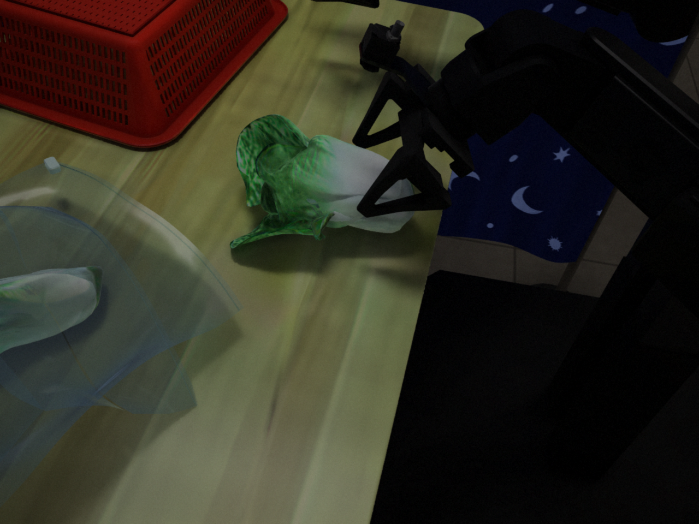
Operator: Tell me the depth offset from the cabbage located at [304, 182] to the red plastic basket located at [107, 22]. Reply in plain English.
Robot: 9.8 centimeters behind.
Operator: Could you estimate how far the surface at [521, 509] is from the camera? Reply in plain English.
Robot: I'd estimate 100.5 centimeters.
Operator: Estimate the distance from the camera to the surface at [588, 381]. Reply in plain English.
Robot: The depth is 93.1 centimeters.
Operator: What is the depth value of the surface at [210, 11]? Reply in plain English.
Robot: The depth is 78.5 centimeters.
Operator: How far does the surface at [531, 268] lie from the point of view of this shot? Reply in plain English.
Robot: Depth: 165.3 centimeters.
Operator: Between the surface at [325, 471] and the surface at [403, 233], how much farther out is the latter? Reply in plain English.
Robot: About 16.6 centimeters further away.
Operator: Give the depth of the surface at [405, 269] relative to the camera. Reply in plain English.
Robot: Somewhere near 64.4 centimeters.
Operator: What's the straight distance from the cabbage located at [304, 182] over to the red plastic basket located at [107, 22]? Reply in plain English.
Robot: Estimated: 29.5 centimeters.
